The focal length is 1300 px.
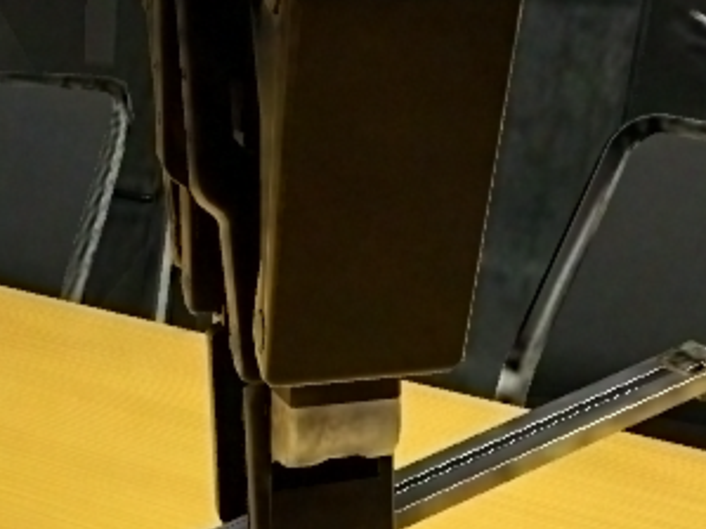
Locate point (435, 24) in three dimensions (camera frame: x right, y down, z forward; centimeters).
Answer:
(0.9, -2.7, 14.5)

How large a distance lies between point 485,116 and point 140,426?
0.570m

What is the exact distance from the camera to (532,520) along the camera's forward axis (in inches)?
24.38

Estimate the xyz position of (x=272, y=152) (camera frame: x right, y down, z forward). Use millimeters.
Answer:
(-9, -13, 154)

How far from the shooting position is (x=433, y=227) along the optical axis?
0.160 m

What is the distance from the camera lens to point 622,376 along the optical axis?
0.780ft

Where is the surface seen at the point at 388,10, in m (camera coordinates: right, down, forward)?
(0.004, -0.028, 0.142)

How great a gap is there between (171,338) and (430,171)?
0.794 meters

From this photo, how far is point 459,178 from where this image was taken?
157mm

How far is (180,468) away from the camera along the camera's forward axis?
633mm

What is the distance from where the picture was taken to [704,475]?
29.33 inches

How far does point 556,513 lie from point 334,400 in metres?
0.475

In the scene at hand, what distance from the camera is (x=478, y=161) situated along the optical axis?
0.156 m

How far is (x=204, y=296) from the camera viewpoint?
0.230 metres

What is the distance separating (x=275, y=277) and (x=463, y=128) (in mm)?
29

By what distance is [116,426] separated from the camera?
2.275 ft

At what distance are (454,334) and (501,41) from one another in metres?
0.041
